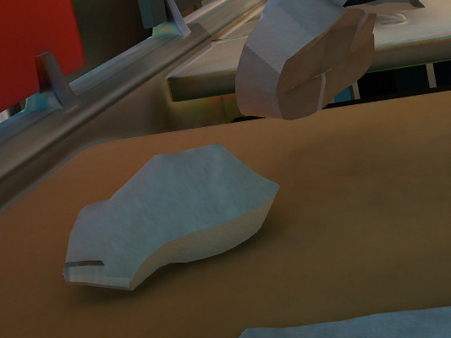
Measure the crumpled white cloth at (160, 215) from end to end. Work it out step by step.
Physical size ≈ 16.6 cm
Endpoints: (66, 254), (258, 175)
Apparent size = sqrt((258 - 66)^2 + (254 - 175)^2) = 208 px
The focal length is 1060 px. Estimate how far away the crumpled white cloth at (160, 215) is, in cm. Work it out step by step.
Depth = focal length * physical size / apparent size = 1060 * 16.6 / 208 = 84.6 cm
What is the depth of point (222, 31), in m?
2.022
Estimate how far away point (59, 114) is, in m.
1.327
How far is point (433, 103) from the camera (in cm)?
115.3
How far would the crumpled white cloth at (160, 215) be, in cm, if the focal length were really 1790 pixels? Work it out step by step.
Depth = focal length * physical size / apparent size = 1790 * 16.6 / 208 = 142.9 cm
